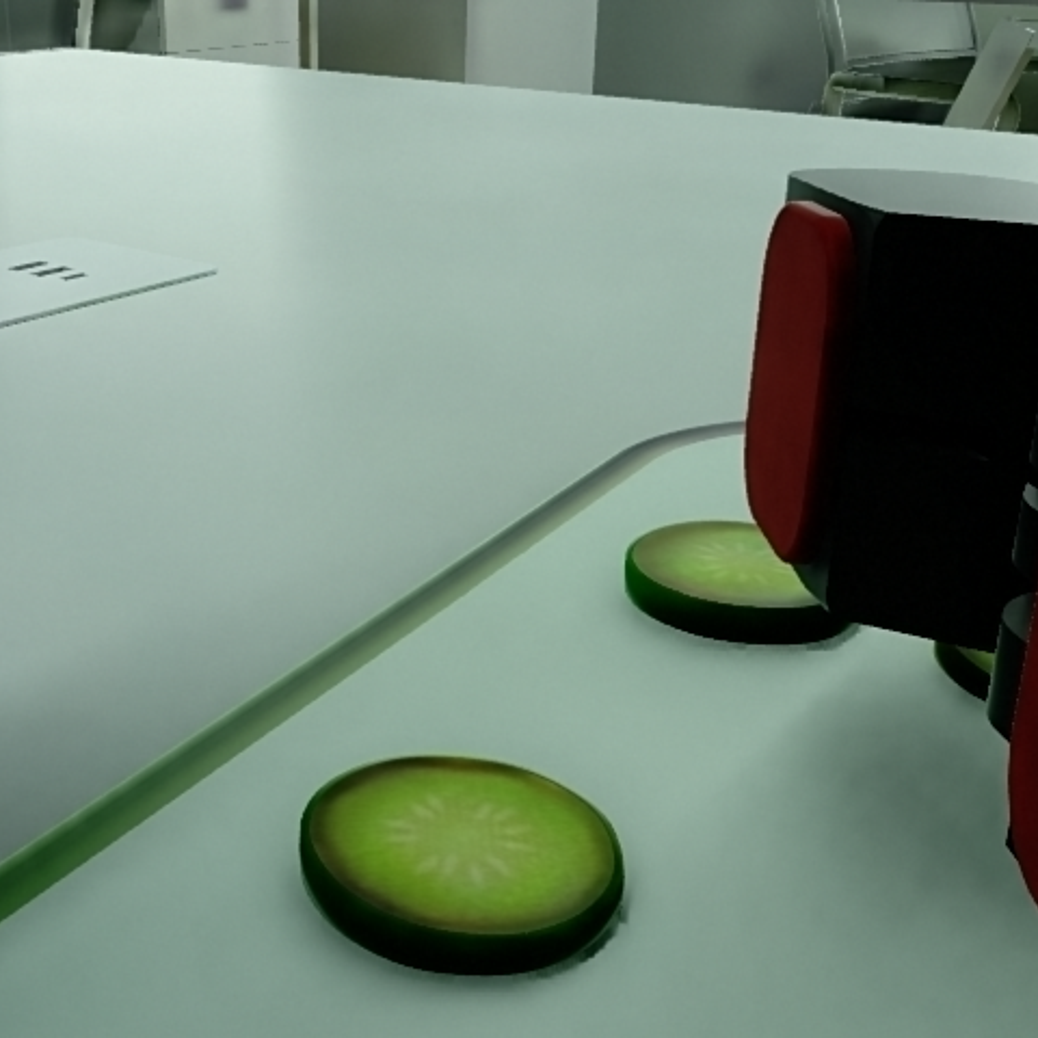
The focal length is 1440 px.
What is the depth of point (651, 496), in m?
0.243
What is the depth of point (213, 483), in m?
0.266
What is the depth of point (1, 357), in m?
0.340
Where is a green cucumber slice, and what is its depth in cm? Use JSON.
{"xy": [546, 872], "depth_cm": 14.2}
